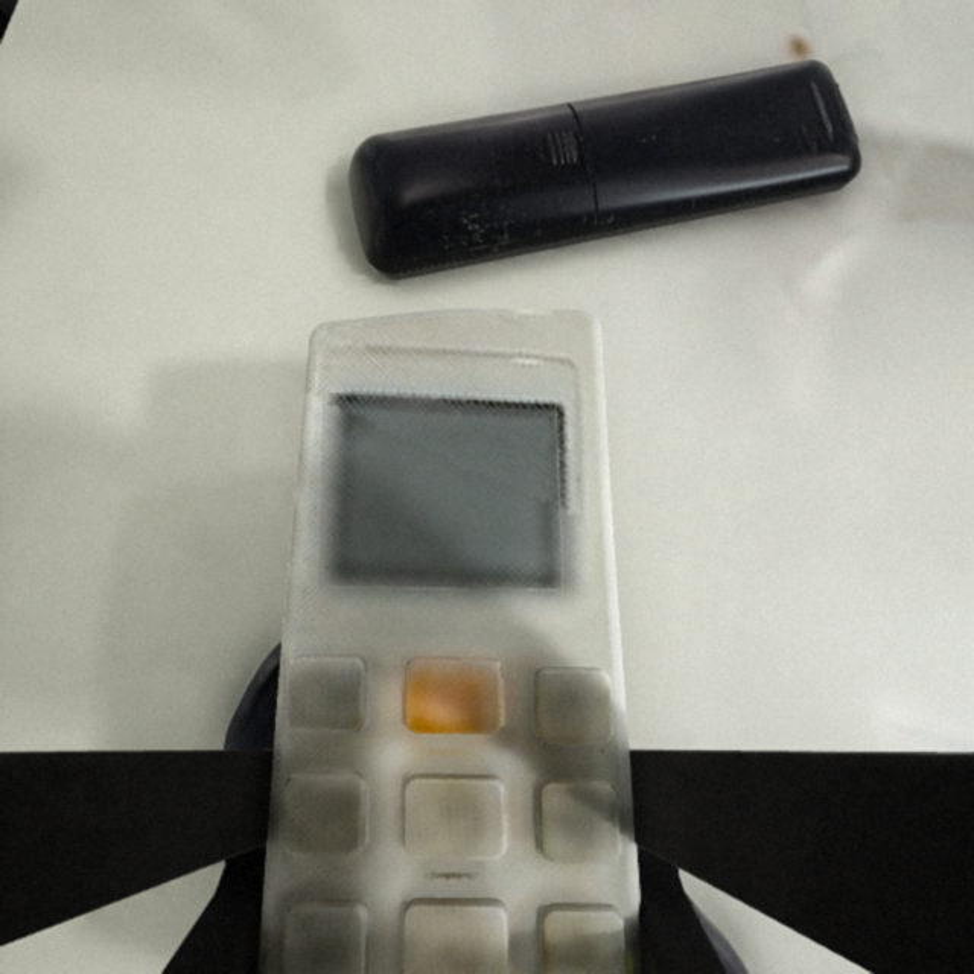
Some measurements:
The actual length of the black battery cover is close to 6.2 cm.
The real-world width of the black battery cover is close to 3.4 cm.
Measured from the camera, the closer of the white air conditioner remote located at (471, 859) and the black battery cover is the white air conditioner remote.
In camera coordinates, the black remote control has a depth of 12.7 cm.
